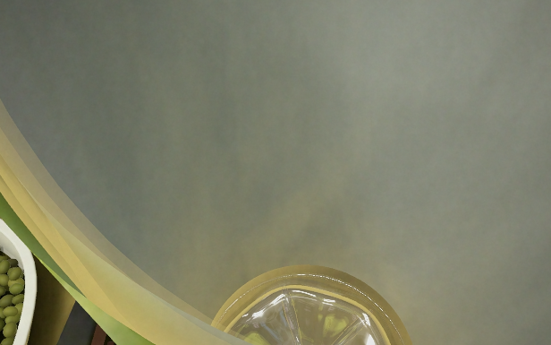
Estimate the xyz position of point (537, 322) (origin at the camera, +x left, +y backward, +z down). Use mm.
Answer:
(-38, -75, 22)

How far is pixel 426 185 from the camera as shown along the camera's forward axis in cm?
10.4

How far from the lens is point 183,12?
0.217 feet

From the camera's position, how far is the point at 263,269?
0.502ft

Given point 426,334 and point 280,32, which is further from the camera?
point 426,334

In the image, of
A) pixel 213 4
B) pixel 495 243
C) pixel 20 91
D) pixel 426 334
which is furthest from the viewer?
pixel 426 334

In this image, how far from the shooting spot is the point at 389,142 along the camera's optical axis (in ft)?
0.330

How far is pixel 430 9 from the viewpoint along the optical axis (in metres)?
0.074

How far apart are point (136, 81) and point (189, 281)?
60 mm

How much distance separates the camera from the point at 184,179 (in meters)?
0.090

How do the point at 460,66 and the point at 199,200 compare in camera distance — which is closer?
the point at 460,66

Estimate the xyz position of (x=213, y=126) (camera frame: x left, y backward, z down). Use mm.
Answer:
(11, -88, -8)

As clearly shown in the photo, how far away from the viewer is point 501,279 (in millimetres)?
90

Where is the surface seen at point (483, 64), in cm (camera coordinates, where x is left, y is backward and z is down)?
(-3.1, -7.6, -1.6)

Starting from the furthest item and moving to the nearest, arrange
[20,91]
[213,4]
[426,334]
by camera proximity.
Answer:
[426,334], [213,4], [20,91]

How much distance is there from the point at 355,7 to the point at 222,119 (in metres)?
0.029

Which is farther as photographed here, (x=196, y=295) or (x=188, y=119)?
(x=196, y=295)

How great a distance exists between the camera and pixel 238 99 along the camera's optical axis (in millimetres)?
87

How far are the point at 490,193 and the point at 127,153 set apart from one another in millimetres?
60

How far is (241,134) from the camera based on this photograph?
3.75 inches

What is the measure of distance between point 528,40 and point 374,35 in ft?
0.073

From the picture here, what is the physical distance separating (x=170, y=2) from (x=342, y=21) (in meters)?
0.028
